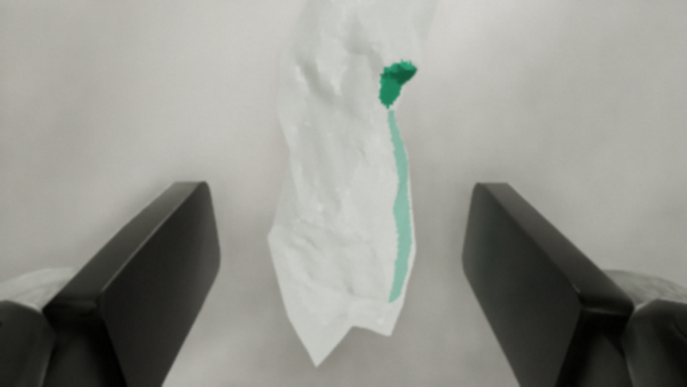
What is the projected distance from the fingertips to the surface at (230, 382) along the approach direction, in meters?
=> About 0.011 meters.
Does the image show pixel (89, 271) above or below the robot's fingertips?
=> Below.
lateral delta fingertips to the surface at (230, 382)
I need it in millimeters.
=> Left by 37 millimeters.
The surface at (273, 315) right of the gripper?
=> Nope.
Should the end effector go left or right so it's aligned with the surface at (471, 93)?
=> Right.
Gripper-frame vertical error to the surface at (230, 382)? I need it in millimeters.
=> Down by 69 millimeters.
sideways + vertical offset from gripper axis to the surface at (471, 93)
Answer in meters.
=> Right by 0.030 meters and up by 0.025 meters.
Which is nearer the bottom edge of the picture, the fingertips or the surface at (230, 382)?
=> The surface at (230, 382).
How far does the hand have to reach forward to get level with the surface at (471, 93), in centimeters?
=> About 1.2 centimeters.
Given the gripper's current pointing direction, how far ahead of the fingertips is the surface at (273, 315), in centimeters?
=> About 1.1 centimeters.
